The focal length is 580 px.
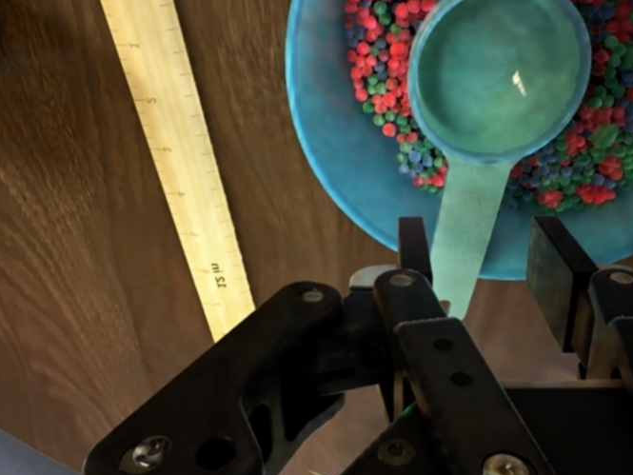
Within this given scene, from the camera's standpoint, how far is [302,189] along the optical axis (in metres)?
0.30

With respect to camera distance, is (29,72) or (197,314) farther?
(197,314)

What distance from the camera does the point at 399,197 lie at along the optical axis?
0.24 metres

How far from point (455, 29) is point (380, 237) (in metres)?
0.08

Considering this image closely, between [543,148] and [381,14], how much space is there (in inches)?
3.11

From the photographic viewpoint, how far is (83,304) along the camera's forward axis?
361mm

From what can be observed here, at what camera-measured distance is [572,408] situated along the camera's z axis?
87mm

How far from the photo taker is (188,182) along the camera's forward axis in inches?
11.70

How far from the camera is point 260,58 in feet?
0.85

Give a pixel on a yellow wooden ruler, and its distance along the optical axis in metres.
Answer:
(187, 155), 0.288 metres

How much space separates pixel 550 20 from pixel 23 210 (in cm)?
27.4

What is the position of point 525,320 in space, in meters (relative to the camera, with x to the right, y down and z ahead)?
(0.126, 0.050, 0.342)

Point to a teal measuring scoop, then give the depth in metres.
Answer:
(517, 93), 0.216 metres

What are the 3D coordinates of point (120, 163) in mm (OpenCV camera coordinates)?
(-97, -37, 299)

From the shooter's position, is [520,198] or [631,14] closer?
[631,14]

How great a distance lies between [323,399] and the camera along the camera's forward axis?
0.404ft

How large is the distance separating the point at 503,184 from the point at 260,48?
4.81 inches

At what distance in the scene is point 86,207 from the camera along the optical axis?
0.32m

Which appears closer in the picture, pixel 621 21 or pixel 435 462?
pixel 435 462
